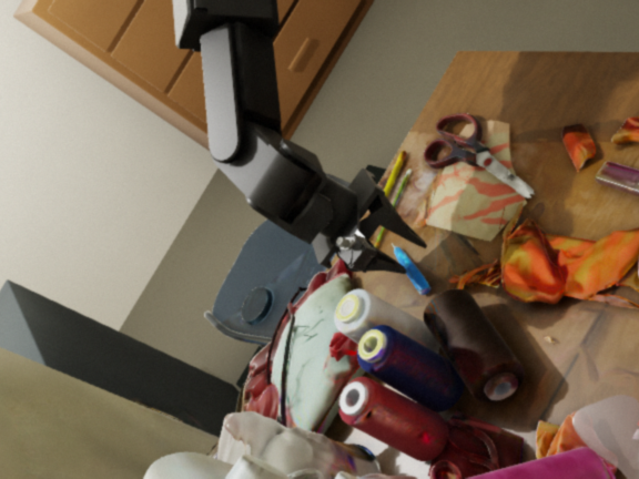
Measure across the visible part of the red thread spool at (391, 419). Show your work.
True size ≈ 4.5 cm
Edge pixels: (381, 441), (404, 396)
Size in the image = √((404 - 381)² + (441 - 396)²) = 51 px
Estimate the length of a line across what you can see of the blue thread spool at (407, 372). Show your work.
True size ≈ 4.9 cm
Edge pixels: (397, 391), (423, 345)
Size in the image = √((423 - 397)² + (391 - 345)²) = 53 px
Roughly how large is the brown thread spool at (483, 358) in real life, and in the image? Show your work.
True size ≈ 11.4 cm
Edge pixels: (439, 293), (508, 396)
Size in the image = √((508 - 439)² + (396 - 293)²) = 124 px
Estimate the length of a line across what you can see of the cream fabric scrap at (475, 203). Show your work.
True size ≈ 7.6 cm
Edge pixels: (461, 233), (491, 174)
Size in the image = √((491 - 461)² + (233 - 174)²) = 66 px
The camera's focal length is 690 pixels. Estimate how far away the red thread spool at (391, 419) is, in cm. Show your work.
Depth = focal length × true size / size in the image = 690 × 4.5 / 51 = 60.9 cm
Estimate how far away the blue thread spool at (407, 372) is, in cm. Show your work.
Depth = focal length × true size / size in the image = 690 × 4.9 / 53 = 63.8 cm
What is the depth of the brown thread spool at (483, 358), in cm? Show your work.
Depth = focal length × true size / size in the image = 690 × 11.4 / 124 = 63.4 cm
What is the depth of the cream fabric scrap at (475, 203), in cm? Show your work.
Depth = focal length × true size / size in the image = 690 × 7.6 / 66 = 79.5 cm
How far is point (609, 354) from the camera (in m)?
0.57
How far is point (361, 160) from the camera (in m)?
2.29
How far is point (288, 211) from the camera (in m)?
0.71
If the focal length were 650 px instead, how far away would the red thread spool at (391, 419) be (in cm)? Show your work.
Depth = focal length × true size / size in the image = 650 × 4.5 / 51 = 57.4 cm
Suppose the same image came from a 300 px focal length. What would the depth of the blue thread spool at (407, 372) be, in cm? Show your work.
Depth = focal length × true size / size in the image = 300 × 4.9 / 53 = 27.7 cm
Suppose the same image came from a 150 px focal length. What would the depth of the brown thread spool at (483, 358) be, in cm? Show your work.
Depth = focal length × true size / size in the image = 150 × 11.4 / 124 = 13.8 cm
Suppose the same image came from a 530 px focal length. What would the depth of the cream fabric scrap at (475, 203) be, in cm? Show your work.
Depth = focal length × true size / size in the image = 530 × 7.6 / 66 = 61.0 cm
